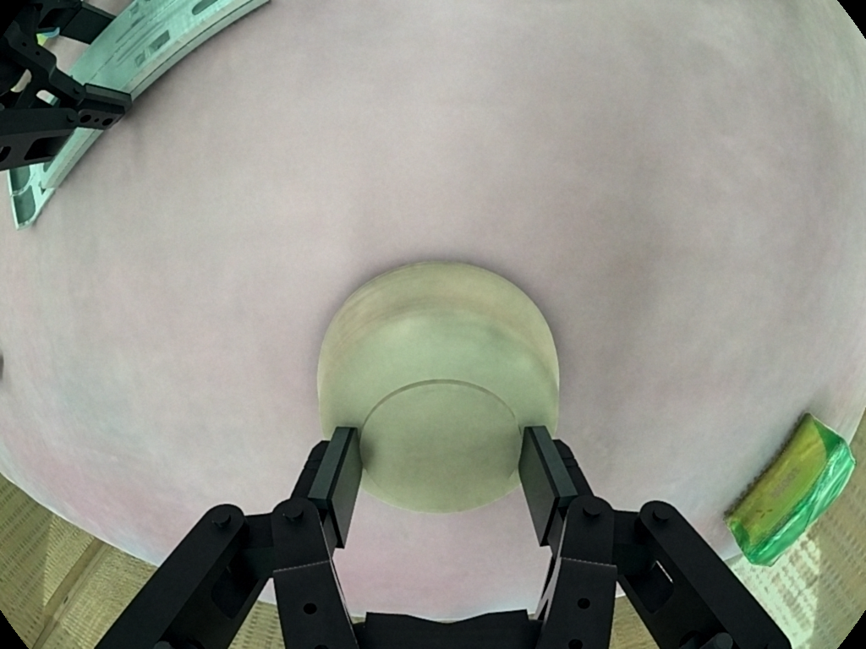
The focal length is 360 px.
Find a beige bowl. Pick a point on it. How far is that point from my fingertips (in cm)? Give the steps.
Where the fingertips would meet: pixel (440, 454), depth ≈ 11.7 cm
Beige bowl: pixel (463, 399), depth ≈ 11.0 cm
Forward = object depth - fingertip depth = 11.0 - 11.7 = -0.7 cm
Right of the fingertips ≈ 0.7 cm
Down from the fingertips ≈ -2.1 cm
Straight-line distance = sqrt(forward^2 + right^2 + down^2) = sqrt((-0.7)^2 + 0.7^2 + (-2.1)^2) = 2.3 cm
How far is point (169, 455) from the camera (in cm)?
19.2
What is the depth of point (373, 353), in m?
0.11
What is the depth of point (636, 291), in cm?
15.5
